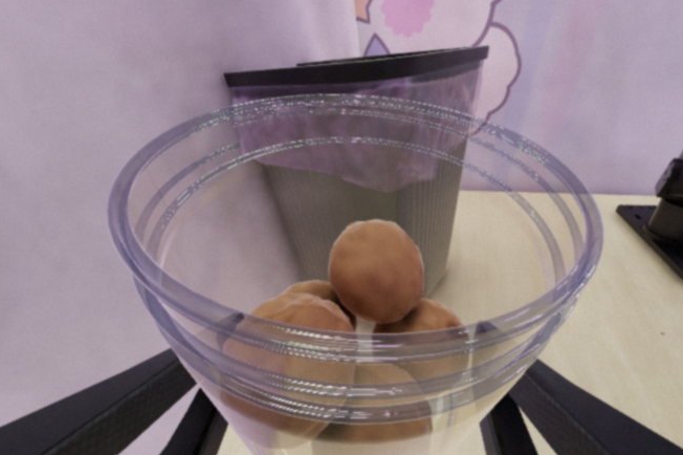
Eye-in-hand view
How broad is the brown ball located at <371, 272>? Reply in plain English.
The width across the brown ball located at <371, 272> works out to 3.3 cm.
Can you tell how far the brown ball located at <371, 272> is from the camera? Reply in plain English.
The brown ball located at <371, 272> is at a depth of 8.7 cm.
